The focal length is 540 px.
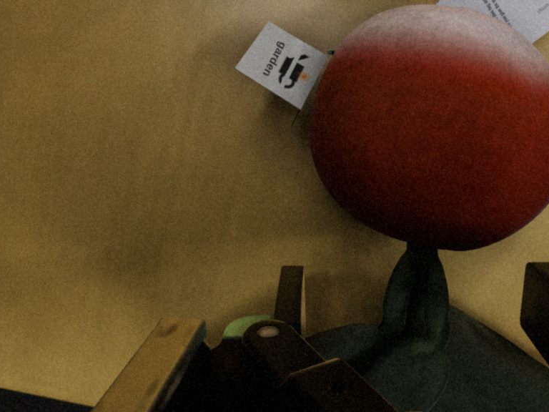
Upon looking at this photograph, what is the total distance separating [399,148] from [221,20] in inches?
3.75

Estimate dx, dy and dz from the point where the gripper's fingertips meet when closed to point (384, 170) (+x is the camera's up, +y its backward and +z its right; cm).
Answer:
(3.5, 2.3, -1.3)

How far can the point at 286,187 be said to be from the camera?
0.710ft

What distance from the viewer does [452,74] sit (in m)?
0.14

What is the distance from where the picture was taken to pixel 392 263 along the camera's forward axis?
0.22 metres

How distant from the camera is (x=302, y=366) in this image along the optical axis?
0.10 metres

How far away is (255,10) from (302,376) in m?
0.14

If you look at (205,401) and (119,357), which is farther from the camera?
(119,357)

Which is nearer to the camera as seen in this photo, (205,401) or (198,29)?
(205,401)

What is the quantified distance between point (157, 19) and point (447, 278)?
15.5cm

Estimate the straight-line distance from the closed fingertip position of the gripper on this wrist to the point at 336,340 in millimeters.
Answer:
38

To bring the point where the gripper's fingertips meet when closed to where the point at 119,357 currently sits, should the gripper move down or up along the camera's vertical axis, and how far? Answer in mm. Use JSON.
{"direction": "down", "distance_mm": 43}

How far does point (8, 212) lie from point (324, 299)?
5.39 inches

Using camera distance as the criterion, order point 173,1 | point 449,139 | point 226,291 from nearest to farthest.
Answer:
point 449,139, point 173,1, point 226,291

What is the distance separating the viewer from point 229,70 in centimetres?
20.5

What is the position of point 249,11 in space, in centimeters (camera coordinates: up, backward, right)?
(7.2, -19.8, -0.9)

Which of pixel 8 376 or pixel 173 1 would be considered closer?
pixel 173 1

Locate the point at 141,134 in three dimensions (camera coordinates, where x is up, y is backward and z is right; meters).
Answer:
(0.028, -0.215, -0.052)

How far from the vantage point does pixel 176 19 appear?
0.20m

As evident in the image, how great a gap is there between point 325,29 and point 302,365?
135 millimetres

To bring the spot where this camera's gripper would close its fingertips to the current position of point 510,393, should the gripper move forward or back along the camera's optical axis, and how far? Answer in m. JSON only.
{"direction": "forward", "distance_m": 0.044}

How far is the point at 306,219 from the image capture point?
220 millimetres

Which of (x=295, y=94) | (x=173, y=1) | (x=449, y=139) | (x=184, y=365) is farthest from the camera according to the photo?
(x=173, y=1)

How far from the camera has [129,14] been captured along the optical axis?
7.95 inches

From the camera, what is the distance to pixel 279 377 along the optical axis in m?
0.10

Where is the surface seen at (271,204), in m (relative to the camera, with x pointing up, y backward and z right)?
(0.001, -0.219, -0.001)

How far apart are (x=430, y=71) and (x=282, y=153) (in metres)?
0.08
